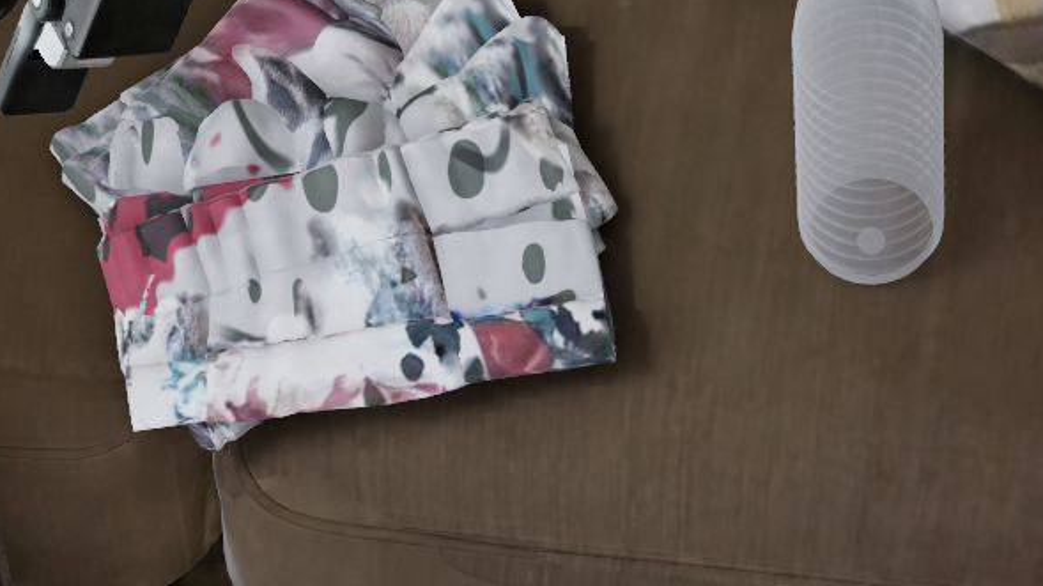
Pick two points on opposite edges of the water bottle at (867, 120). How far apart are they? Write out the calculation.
True span ~ 6.0 cm
Edge pixels: (795, 120), (943, 120)
Span in pixels = 943 - 795 = 148 px
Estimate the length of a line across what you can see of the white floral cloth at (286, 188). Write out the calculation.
True span ~ 20.9 cm
Edge pixels: (99, 244), (571, 103)
Span in pixels = sqrt((571 - 99)**2 + (244 - 103)**2) = 493 px
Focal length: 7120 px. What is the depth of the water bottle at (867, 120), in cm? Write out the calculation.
Distance = focal length * true span / span in pixels = 7120 * 6.0 / 148 = 288.6 cm
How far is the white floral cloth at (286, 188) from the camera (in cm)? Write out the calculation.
Distance = focal length * true span / span in pixels = 7120 * 20.9 / 493 = 301.8 cm
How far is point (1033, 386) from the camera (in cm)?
292.5
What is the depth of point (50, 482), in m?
2.988
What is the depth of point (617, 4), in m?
3.055
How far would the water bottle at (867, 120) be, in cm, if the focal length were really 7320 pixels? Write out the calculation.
Distance = focal length * true span / span in pixels = 7320 * 6.0 / 148 = 296.8 cm
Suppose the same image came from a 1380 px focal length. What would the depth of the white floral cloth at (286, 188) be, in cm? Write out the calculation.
Distance = focal length * true span / span in pixels = 1380 * 20.9 / 493 = 58.5 cm
